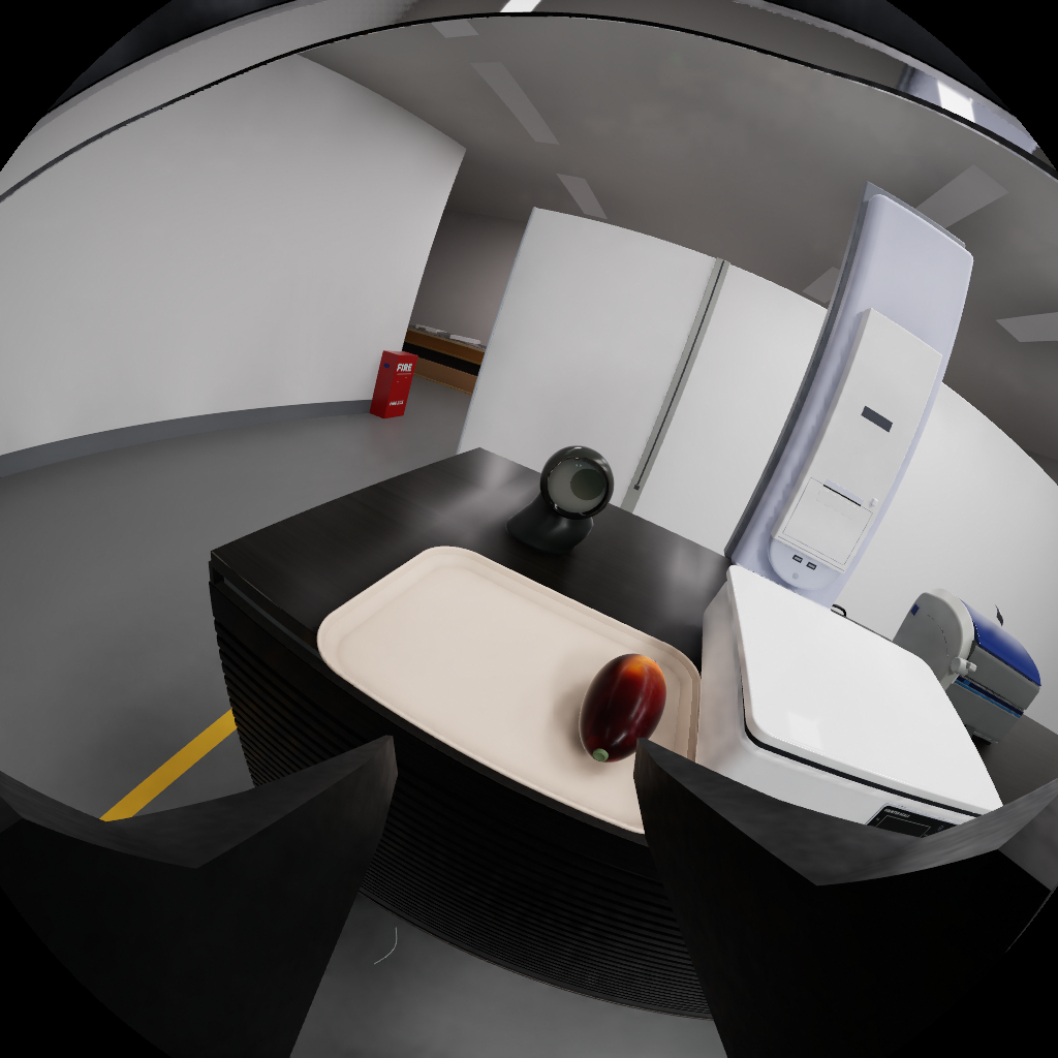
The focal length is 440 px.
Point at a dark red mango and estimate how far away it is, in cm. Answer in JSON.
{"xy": [632, 708], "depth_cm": 30.2}
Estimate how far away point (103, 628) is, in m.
1.014
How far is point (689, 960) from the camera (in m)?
0.360
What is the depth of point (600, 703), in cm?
31.0
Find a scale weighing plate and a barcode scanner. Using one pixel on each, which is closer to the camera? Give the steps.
Scale weighing plate: pixel (813, 701), depth ≈ 29.5 cm
Barcode scanner: pixel (553, 522), depth ≈ 59.7 cm
Comparison: 29.5 < 59.7
Answer: scale weighing plate
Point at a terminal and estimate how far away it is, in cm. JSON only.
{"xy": [835, 410], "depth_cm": 60.8}
